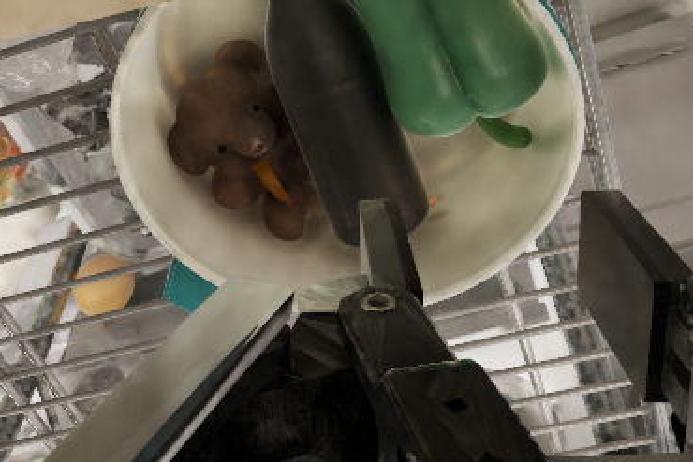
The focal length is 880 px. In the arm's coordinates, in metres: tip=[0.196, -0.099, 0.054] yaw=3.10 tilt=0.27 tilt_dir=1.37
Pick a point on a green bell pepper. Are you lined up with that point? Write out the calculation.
Green bell pepper: at (474, 49)
Going straight down, the gripper lands at: (444, 47)
Gap right in the picture ≈ 0.008 m
Gap up in the picture ≈ 0.000 m
Picture right, in the arm's axes = (cos(yaw), sin(yaw)) = (cos(3.10), sin(3.10)) = (-0.999, 0.042)
Picture up, in the arm's axes = (-sin(yaw), cos(yaw)) = (-0.042, -0.999)
Move = gap right × picture right + gap up × picture up = 0.008 × (-0.999, 0.042) + 0.000 × (-0.042, -0.999) = (-0.008, 0.000) m
Goal = tip + move = (0.196, -0.099) + (-0.008, 0.000) = (0.188, -0.099) m
Length of the move = √((-0.008)² + 0.000²) = 0.008 m
Lined up (within 0.02 m)? 0.008 < 0.02, so yes
